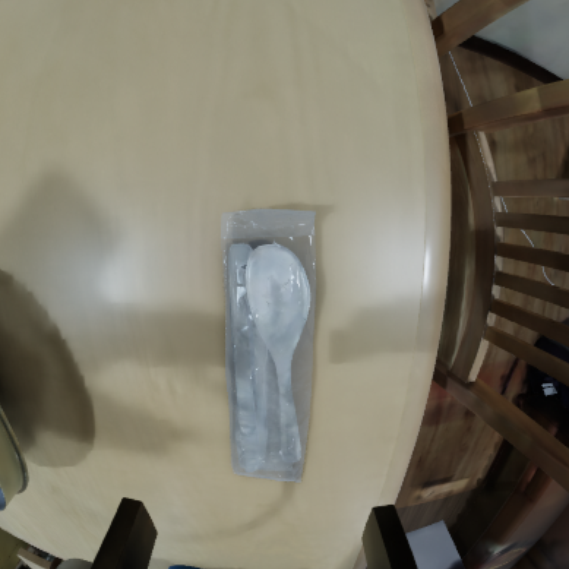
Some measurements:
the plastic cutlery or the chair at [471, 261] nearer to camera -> the plastic cutlery
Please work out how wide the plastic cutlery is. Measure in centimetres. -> 5.0 centimetres
